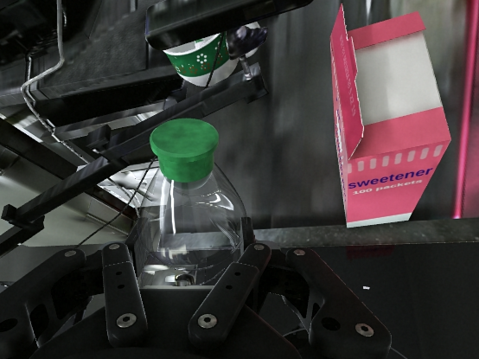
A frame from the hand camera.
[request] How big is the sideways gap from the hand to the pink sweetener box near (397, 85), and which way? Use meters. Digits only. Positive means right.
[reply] 0.14
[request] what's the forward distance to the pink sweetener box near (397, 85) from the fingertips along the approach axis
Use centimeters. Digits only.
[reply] 6
